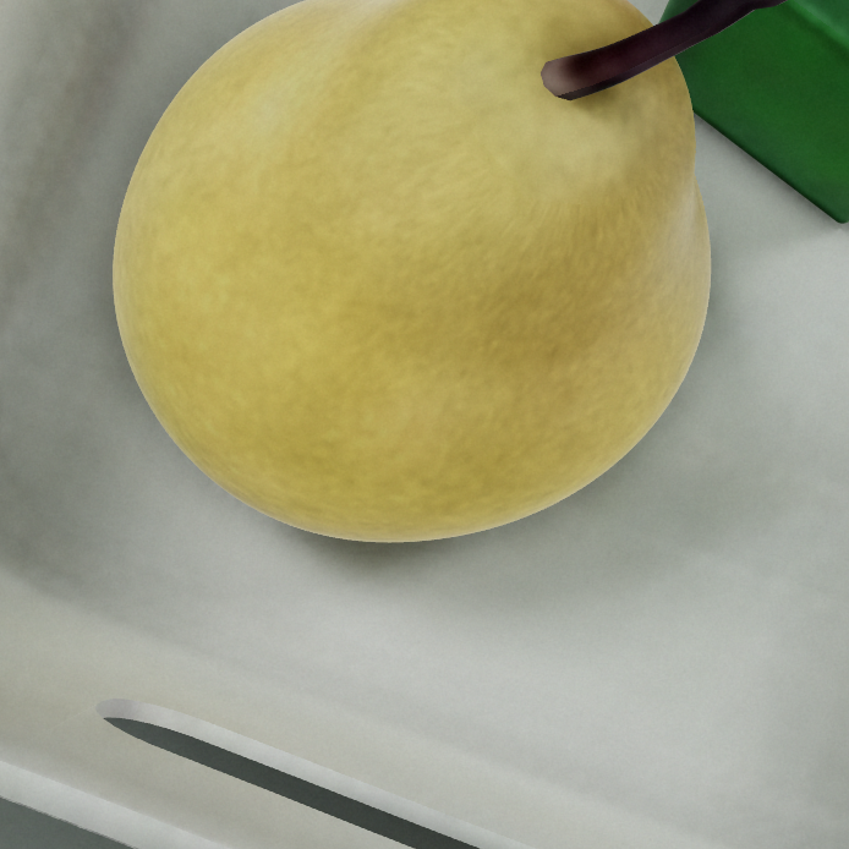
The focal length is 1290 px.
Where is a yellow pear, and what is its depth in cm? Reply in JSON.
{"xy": [396, 274], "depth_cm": 12.6}
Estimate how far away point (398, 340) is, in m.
0.131
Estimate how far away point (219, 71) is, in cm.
15.0
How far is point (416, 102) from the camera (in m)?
0.117
